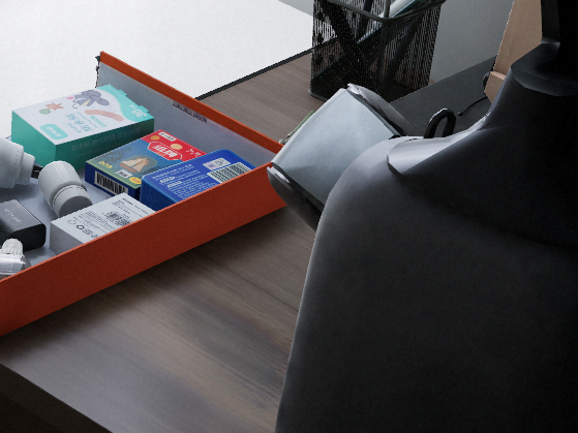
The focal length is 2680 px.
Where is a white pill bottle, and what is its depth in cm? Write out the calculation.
Position in the image: (63, 171)
Opposite edges: (43, 194), (76, 171)
Size in pixels = √((76 - 43)² + (194 - 171)²) = 40 px
Actual size ≈ 3.1 cm
Depth = focal length × actual size / size in pixels = 2680 × 3.1 / 40 = 207.7 cm
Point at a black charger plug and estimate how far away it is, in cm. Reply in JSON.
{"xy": [3, 220], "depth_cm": 199.6}
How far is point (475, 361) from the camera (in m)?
1.37
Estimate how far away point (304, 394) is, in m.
1.45
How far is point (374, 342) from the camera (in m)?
1.41
